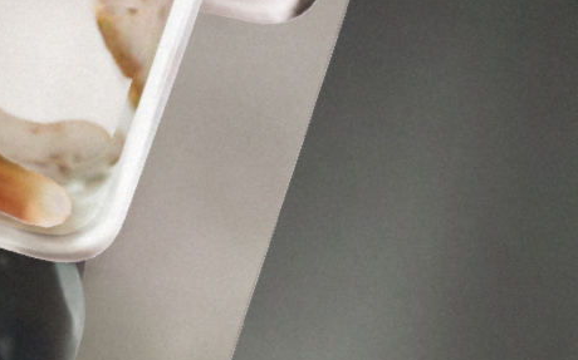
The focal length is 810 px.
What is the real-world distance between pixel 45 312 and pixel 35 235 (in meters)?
0.186

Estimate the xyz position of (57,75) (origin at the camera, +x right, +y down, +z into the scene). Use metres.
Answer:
(-0.076, -0.034, 0.261)

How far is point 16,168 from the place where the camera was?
18.6cm

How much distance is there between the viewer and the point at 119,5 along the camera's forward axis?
9.97 inches

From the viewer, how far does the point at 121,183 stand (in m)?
0.232

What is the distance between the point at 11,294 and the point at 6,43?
0.540 ft

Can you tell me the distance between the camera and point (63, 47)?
0.258 meters

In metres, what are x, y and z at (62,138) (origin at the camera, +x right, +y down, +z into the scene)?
(-0.076, -0.014, 0.269)

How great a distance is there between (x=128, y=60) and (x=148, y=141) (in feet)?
0.135

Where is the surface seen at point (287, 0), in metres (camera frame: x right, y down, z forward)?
(-0.001, -0.057, 0.255)

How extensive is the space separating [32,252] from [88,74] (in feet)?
0.203

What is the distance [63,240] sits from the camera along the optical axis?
0.780 ft

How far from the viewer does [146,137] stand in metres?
0.229

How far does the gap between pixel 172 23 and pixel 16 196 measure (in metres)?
0.067

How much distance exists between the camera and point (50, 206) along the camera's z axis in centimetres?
18.5

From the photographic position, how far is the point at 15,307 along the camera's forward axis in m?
0.380

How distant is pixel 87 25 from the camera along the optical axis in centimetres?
25.6

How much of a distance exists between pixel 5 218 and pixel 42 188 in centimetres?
6.1
